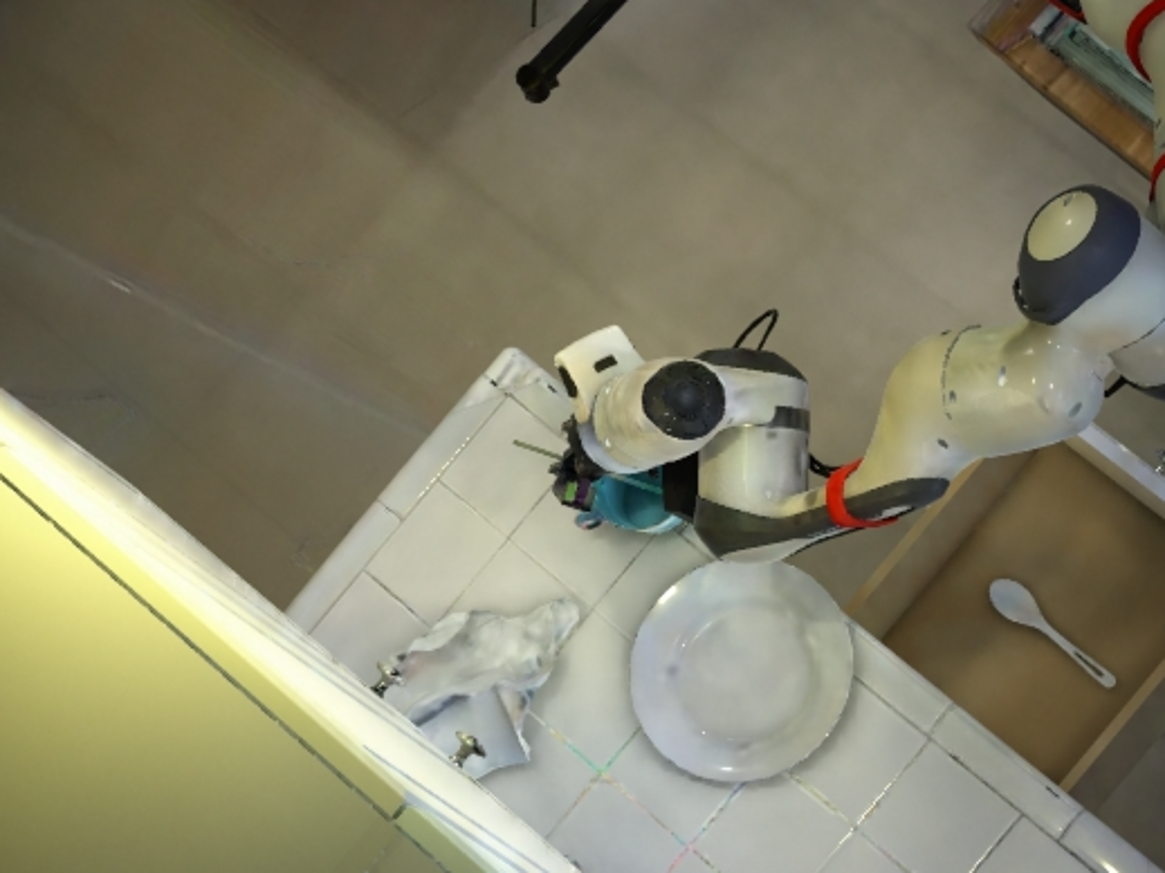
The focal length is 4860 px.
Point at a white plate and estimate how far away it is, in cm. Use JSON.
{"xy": [721, 629], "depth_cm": 448.5}
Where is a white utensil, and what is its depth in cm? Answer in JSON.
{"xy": [1011, 593], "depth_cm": 461.4}
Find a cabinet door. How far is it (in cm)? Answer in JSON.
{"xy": [380, 768], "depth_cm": 306.8}
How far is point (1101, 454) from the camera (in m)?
4.510
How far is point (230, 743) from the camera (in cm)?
309.6
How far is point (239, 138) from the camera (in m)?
5.854
